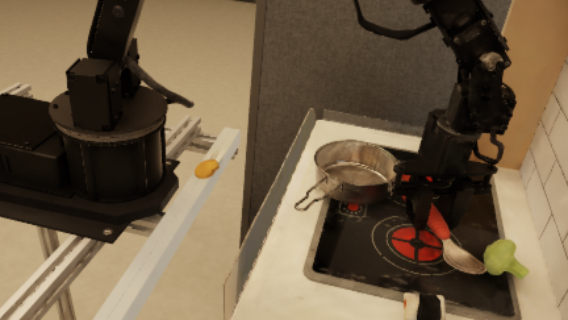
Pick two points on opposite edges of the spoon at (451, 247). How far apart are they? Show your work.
Physical size ≈ 6.7 cm
Endpoints: (428, 220), (474, 273)
Size in pixels = √((474 - 428)² + (273 - 220)²) = 70 px
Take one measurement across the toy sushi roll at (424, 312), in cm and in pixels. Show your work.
Physical size ≈ 3.2 cm
Endpoints: (403, 312), (445, 312)
Size in pixels = 445 - 403 = 42 px
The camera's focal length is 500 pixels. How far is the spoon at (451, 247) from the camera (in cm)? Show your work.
Distance = focal length × physical size / size in pixels = 500 × 6.7 / 70 = 47.9 cm
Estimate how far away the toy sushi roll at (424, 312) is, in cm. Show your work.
Distance = focal length × physical size / size in pixels = 500 × 3.2 / 42 = 38.1 cm
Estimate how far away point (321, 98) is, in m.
0.87
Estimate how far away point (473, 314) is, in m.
0.43
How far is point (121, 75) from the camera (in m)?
0.44
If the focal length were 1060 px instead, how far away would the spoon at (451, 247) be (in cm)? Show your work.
Distance = focal length × physical size / size in pixels = 1060 × 6.7 / 70 = 101.5 cm
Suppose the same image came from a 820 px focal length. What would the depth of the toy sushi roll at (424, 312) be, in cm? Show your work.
Distance = focal length × physical size / size in pixels = 820 × 3.2 / 42 = 62.5 cm
